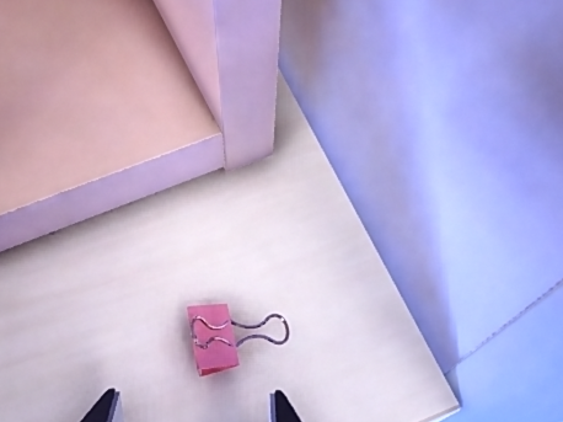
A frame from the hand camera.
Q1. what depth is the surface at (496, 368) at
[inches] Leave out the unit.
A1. 4.5

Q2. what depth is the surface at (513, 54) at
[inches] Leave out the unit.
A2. 3.4

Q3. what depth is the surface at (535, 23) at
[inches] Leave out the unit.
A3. 3.1

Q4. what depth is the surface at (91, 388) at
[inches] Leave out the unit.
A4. 5.1

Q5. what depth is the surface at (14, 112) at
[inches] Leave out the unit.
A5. 5.7

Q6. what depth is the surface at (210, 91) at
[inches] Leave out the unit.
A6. 5.5

